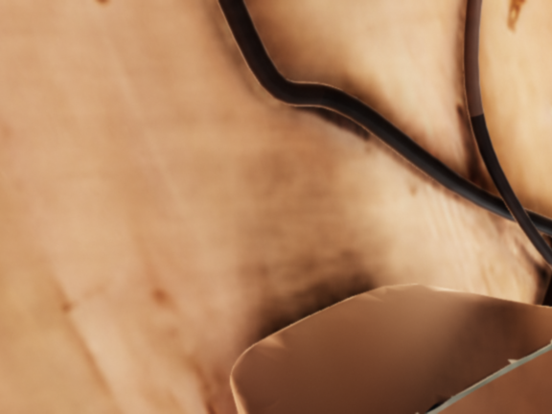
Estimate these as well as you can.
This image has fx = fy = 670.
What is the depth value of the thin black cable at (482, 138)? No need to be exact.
~16 centimetres.
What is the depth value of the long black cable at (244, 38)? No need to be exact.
~13 centimetres.
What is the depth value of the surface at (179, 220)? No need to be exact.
~13 centimetres.
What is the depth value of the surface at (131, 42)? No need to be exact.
~12 centimetres.
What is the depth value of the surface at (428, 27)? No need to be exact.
~15 centimetres.
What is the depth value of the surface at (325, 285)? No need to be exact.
~15 centimetres.
